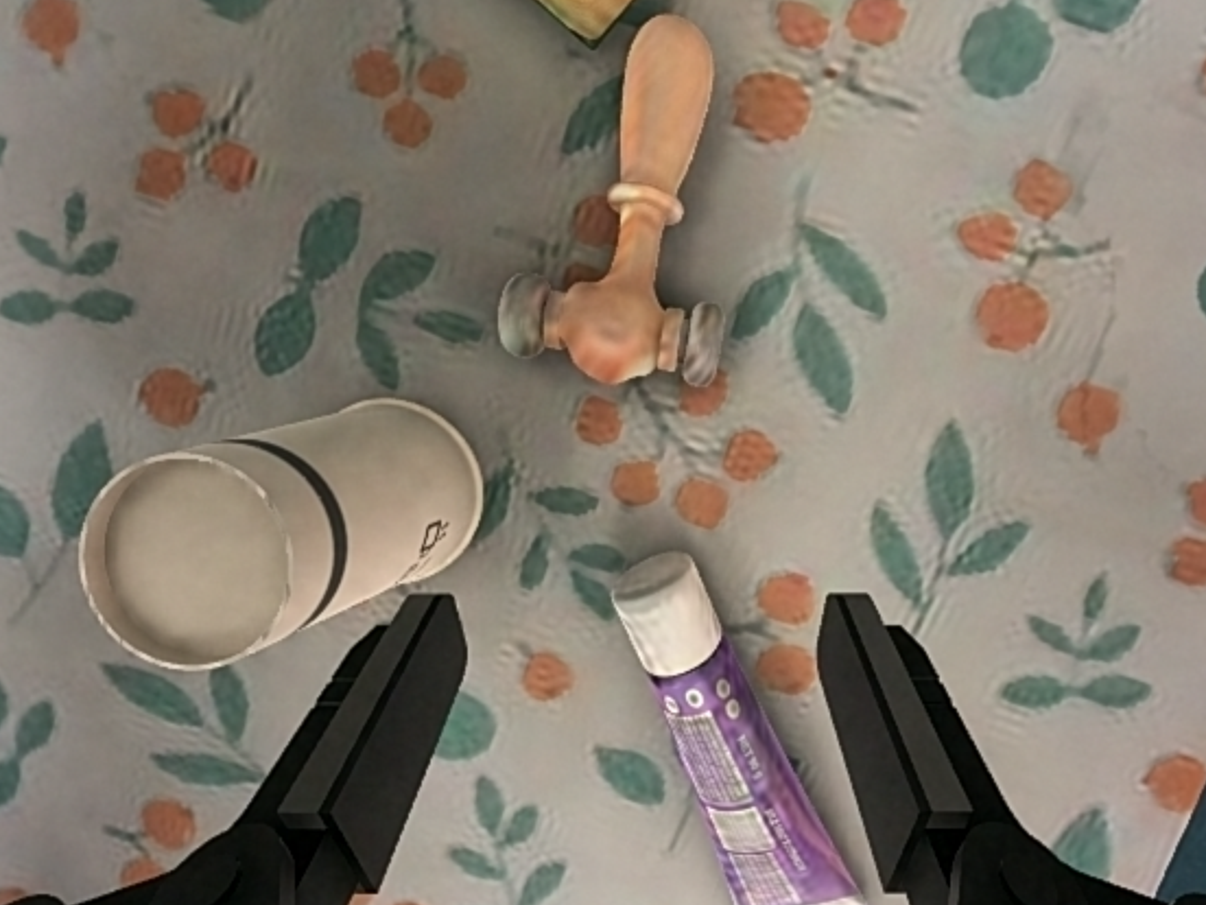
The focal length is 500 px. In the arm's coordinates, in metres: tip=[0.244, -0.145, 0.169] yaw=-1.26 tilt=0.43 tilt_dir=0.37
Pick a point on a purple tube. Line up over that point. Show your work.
Purple tube: pixel (757, 858)
Spot straight below the gripper: (660, 505)
Gap right in the picture: about 0.035 m
Gap up in the picture: about -0.129 m
Picture right, in the arm's axes = (cos(yaw), sin(yaw)) = (cos(-1.26), sin(-1.26)) = (0.306, -0.952)
Picture up, in the arm's axes = (-sin(yaw), cos(yaw)) = (0.952, 0.306)
Move = gap right * picture right + gap up * picture up = 0.035 * (0.306, -0.952) + (-0.129) * (0.952, 0.306) = (-0.112, -0.073) m
Goal = tip + move = (0.244, -0.145) + (-0.112, -0.073) = (0.132, -0.218) m
Length of the move = sqrt((-0.112)^2 + (-0.073)^2) = 0.134 m
Lined up before moving (within 0.02 m)? 0.134 >= 0.02, so no
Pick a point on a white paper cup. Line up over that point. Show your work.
White paper cup: pixel (278, 569)
Spot straight below the gripper: (660, 505)
Gap right in the picture: about -0.091 m
Gap up in the picture: about 0.002 m
Picture right, in the arm's axes = (cos(yaw), sin(yaw)) = (cos(-1.26), sin(-1.26)) = (0.306, -0.952)
Picture up, in the arm's axes = (-sin(yaw), cos(yaw)) = (0.952, 0.306)
Move = gap right * picture right + gap up * picture up = -0.091 * (0.306, -0.952) + 0.002 * (0.952, 0.306) = (-0.026, 0.087) m
Goal = tip + move = (0.244, -0.145) + (-0.026, 0.087) = (0.218, -0.058) m
Length of the move = sqrt((-0.026)^2 + 0.087^2) = 0.091 m
Lined up before moving (within 0.02 m)? 0.091 >= 0.02, so no
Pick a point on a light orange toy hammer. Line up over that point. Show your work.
Light orange toy hammer: pixel (660, 125)
Spot straight below the gripper: (660, 505)
Gap right in the picture: about 0.002 m
Gap up in the picture: about 0.134 m
Picture right, in the arm's axes = (cos(yaw), sin(yaw)) = (cos(-1.26), sin(-1.26)) = (0.306, -0.952)
Picture up, in the arm's axes = (-sin(yaw), cos(yaw)) = (0.952, 0.306)
Move = gap right * picture right + gap up * picture up = 0.002 * (0.306, -0.952) + 0.134 * (0.952, 0.306) = (0.128, 0.039) m
Goal = tip + move = (0.244, -0.145) + (0.128, 0.039) = (0.372, -0.106) m
Length of the move = sqrt(0.128^2 + 0.039^2) = 0.134 m
Lined up before moving (within 0.02 m)? 0.134 >= 0.02, so no
